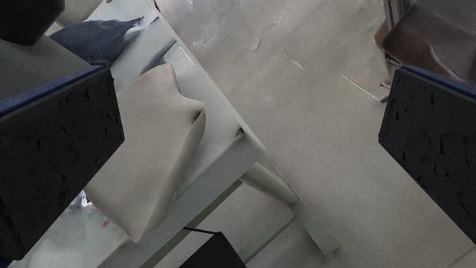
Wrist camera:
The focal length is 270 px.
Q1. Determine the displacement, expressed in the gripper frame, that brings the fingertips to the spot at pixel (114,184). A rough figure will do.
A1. Head 4 inches to the left, 3 inches down and 3 inches forward.

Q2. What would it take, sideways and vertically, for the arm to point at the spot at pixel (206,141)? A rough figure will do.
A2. Slide 1 inch to the left and 3 inches down.

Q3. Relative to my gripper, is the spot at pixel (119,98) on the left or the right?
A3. Easy: left.

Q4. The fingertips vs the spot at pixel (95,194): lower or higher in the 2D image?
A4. The fingertips are higher in the 2D image.

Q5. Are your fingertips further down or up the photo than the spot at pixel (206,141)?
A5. In the photo, the fingertips appear further up.

